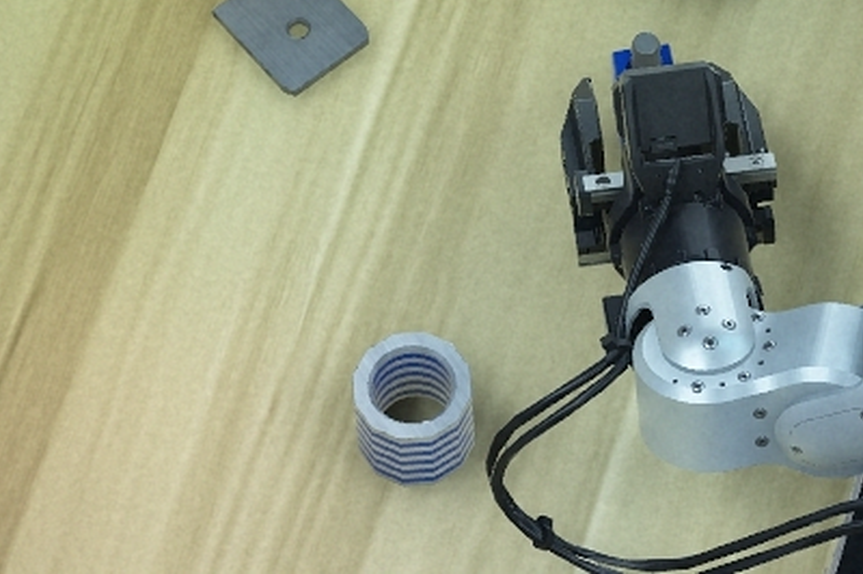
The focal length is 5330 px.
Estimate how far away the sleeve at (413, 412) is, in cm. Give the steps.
True size ≈ 6.2 cm
Endpoints: (408, 332), (419, 485)
Apparent size = √((419 - 408)² + (485 - 332)²) = 153 px
Depth = focal length × true size / apparent size = 5330 × 6.2 / 153 = 216.0 cm
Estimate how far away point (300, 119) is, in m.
2.187
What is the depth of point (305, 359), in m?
2.135
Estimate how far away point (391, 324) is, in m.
2.142
